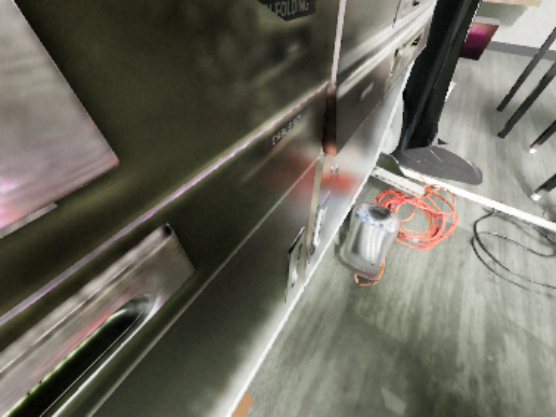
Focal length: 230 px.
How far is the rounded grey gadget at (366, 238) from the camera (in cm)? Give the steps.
Physical size ~ 26.2 cm
Edges: (351, 272), (382, 206)
Size in pixels = sqrt((382 - 351)**2 + (272 - 206)**2) = 73 px
Depth = focal length * physical size / size in pixels = 230 * 26.2 / 73 = 82.5 cm
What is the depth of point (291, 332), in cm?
66.1
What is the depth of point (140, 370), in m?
0.14
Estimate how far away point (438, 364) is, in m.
0.62
